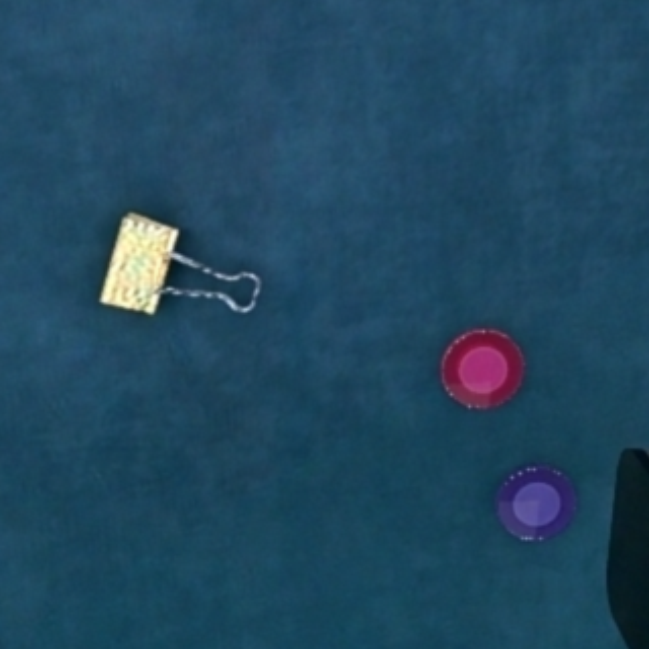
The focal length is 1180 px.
How far is the purple magnet near [530, 487] located from the pink magnet near [481, 359]? Don't use digits. five centimetres
Please tell me the depth of the yellow binder clip near [126, 289] as seen from the camera. Don't use digits. forty-two centimetres
Range to the pink magnet near [481, 359]? Don't use digits. forty-four centimetres
Camera distance of the purple magnet near [530, 487]? Don't use digits. forty-five centimetres
